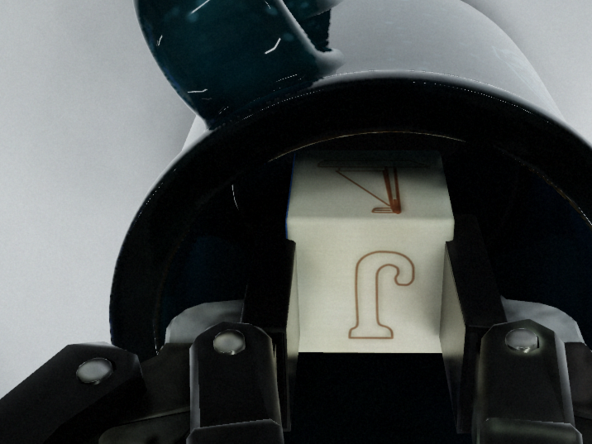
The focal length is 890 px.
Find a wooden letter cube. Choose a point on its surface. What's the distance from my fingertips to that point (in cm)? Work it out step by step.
Where the fingertips would meet: at (367, 255), depth ~ 17.3 cm
Wooden letter cube: at (372, 271), depth ~ 16.1 cm
Forward = object depth - fingertip depth = 16.1 - 17.3 = -1.2 cm
Right of the fingertips ~ 0.1 cm
Down from the fingertips ~ 0.2 cm
Total distance = sqrt(forward**2 + right**2 + down**2) = sqrt((-1.2)**2 + 0.1**2 + 0.2**2) = 1.2 cm
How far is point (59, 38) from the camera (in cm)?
23.5
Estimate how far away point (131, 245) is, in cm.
15.7
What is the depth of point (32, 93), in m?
0.242
